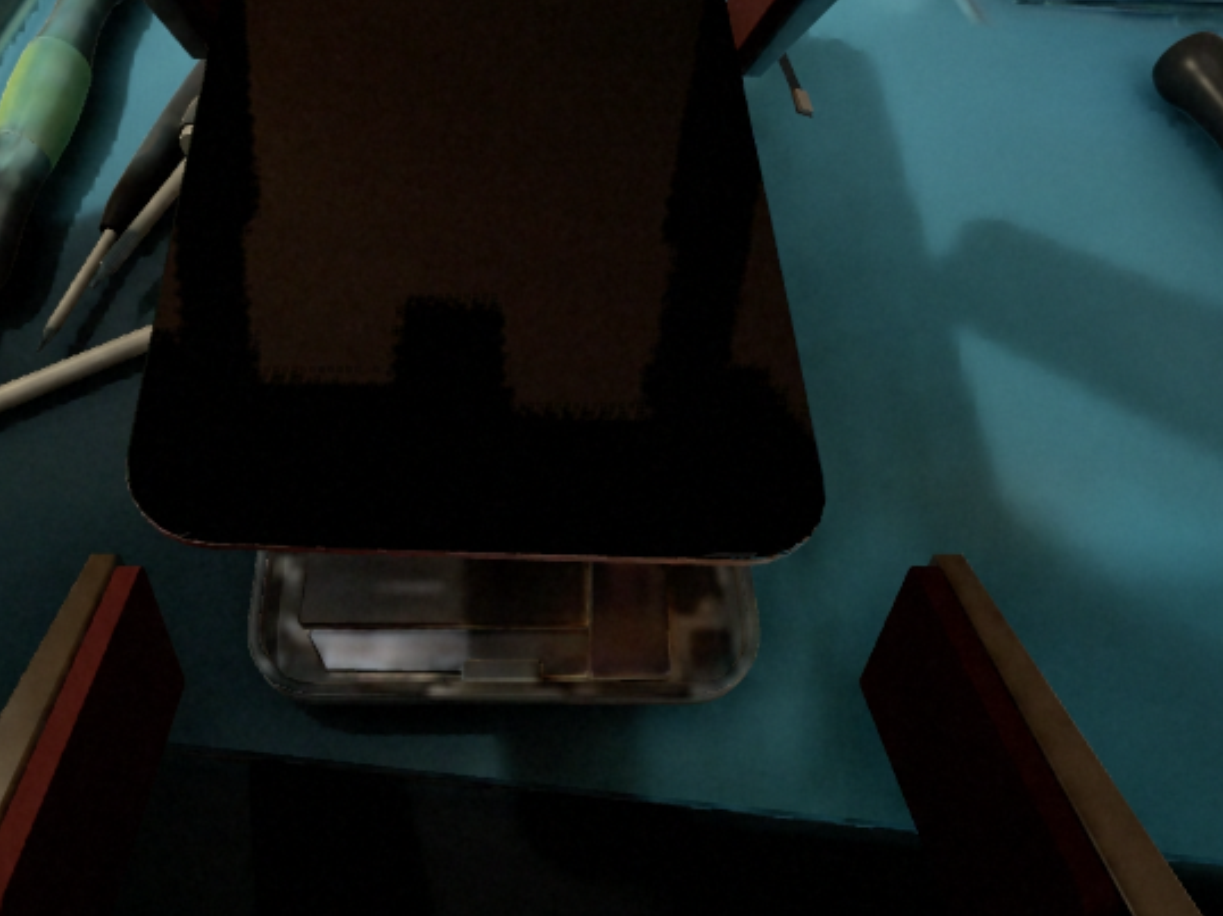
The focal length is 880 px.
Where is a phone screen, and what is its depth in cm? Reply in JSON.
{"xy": [542, 255], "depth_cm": 11.1}
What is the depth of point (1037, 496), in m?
0.152
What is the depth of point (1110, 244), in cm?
17.9
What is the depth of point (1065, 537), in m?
0.148
